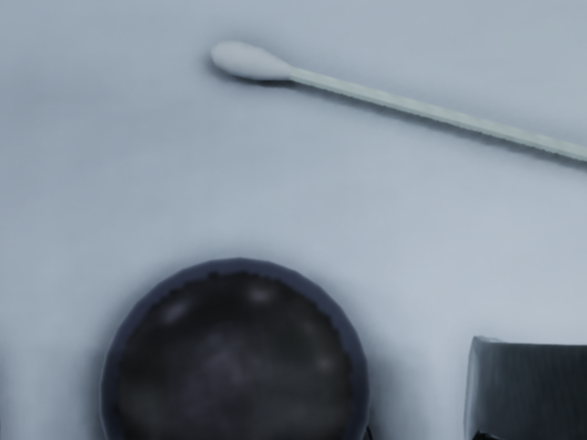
1. Quick one: lateral offset from the jaws to the point at (341,325) in inches?
right by 0.5
2. Would moving the gripper 3in in its pointing direction leave it still before the cotton swab @ (262,66)? Reply YES or NO.
NO
3. What is the remaining forward travel for the fingers to reach the point at (341,325) in inches?
0.3
